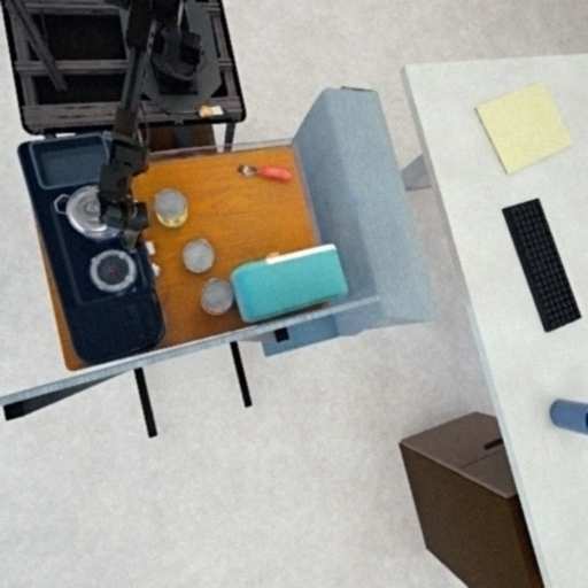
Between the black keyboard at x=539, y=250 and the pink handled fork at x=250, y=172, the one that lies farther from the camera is the black keyboard.
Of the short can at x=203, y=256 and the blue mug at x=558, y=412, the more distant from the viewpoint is the blue mug.
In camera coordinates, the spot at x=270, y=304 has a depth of 688 mm.
